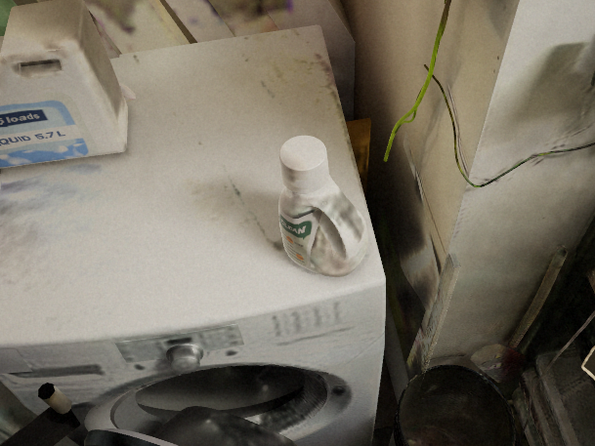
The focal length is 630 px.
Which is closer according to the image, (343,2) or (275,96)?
(275,96)

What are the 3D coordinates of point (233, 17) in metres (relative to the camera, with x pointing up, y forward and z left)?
(0.459, 1.393, 0.141)

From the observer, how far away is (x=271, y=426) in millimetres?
1494

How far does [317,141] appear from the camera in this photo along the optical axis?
890 millimetres

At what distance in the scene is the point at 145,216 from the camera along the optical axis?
112.1 cm

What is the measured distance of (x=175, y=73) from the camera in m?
1.338

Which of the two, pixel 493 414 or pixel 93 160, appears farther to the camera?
pixel 493 414

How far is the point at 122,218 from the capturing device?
1.122 m

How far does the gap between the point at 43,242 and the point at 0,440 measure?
537mm

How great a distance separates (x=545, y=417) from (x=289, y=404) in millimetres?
579

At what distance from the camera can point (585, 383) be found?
1.349 meters

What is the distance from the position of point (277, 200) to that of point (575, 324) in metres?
0.613

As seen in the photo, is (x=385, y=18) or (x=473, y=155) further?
(x=385, y=18)

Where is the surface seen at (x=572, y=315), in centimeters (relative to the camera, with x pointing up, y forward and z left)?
(-17.7, 119.9, -52.4)

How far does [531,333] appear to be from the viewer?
4.521ft

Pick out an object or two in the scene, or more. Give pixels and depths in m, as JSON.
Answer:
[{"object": "large white jug", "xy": [67, 87], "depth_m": 1.053}, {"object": "small detergent bottle", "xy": [334, 227], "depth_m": 0.982}]

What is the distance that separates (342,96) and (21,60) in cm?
88.3

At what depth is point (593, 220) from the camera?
1.029m
